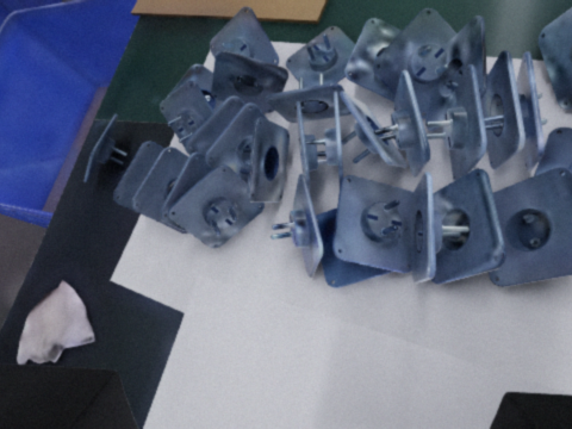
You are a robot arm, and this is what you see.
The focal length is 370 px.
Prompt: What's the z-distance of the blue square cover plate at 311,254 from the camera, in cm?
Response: 27.4 cm

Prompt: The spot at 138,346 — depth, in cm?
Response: 34.2 cm

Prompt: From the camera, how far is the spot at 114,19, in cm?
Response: 80.0 cm

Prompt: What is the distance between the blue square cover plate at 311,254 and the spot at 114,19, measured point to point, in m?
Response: 0.793 m

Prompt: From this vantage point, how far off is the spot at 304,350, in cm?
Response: 28.5 cm

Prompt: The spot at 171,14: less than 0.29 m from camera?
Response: no

